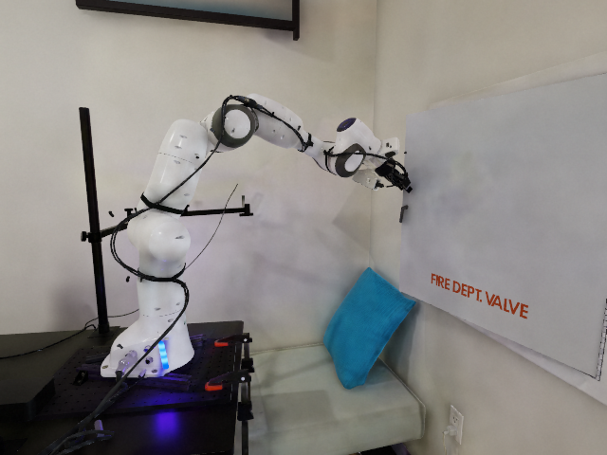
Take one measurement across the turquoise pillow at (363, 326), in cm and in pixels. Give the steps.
True span ≈ 46.4 cm
Edge pixels: (335, 370), (390, 284)
Apparent span = sqrt((390 - 335)^2 + (370 - 284)^2) = 102 px
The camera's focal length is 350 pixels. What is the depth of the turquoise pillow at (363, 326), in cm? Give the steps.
Distance from the camera = focal length * true span / apparent span = 350 * 46.4 / 102 = 159.2 cm
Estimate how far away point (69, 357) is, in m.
1.011
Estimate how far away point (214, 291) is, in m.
1.722
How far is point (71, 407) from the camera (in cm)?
78.1
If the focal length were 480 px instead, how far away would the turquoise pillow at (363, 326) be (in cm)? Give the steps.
Distance from the camera = focal length * true span / apparent span = 480 * 46.4 / 102 = 218.4 cm
